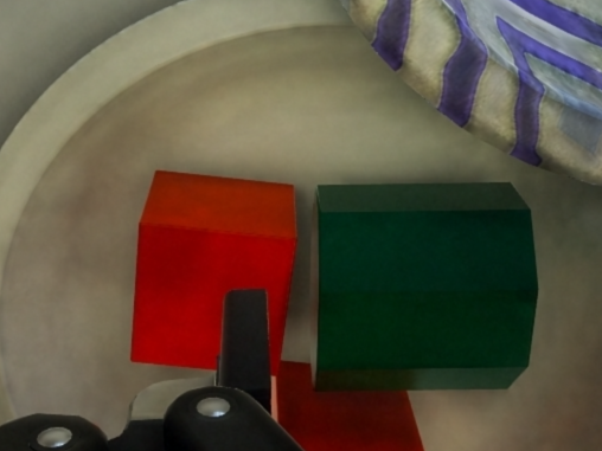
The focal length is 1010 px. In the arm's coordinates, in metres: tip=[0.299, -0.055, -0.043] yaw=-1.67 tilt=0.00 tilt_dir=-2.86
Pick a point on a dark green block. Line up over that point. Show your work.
Dark green block: at (439, 315)
Spot straight below the gripper: (433, 304)
Error right in the picture ≈ 0.001 m
Error up in the picture ≈ -0.002 m
Picture right, in the arm's axes = (cos(yaw), sin(yaw)) = (cos(-1.67), sin(-1.67)) = (-0.099, -0.995)
Picture up, in the arm's axes = (-sin(yaw), cos(yaw)) = (0.995, -0.099)
Move = error right * picture right + error up * picture up = 0.001 * (-0.099, -0.995) + (-0.002) * (0.995, -0.099) = (-0.002, -0.001) m
New position = tip + move = (0.299, -0.055) + (-0.002, -0.001) = (0.297, -0.056) m
Distance to move = sqrt((-0.002)^2 + (-0.001)^2) = 0.002 m
Already lined up (within 0.02 m)? 0.002 < 0.02, so yes
